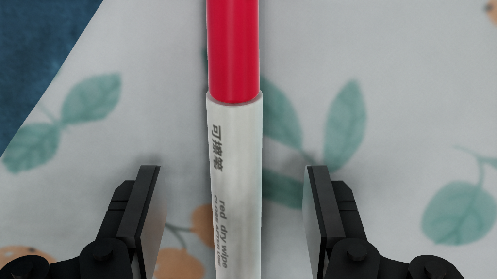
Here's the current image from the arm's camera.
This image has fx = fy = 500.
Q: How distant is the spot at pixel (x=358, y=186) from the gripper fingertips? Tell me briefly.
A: Around 0.048 metres to the spot at pixel (x=358, y=186).
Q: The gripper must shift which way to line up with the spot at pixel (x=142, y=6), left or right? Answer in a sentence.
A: Pretty sure it's left.
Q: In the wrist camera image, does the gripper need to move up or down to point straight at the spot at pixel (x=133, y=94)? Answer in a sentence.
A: Shift up, then it points at the spot at pixel (x=133, y=94).
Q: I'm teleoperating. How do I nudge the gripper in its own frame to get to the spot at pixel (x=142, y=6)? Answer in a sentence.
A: In the end effector's own frame, reaching the spot at pixel (x=142, y=6) takes a move of 0.027 metres to the left, 0.059 metres up and 0.014 metres forward.
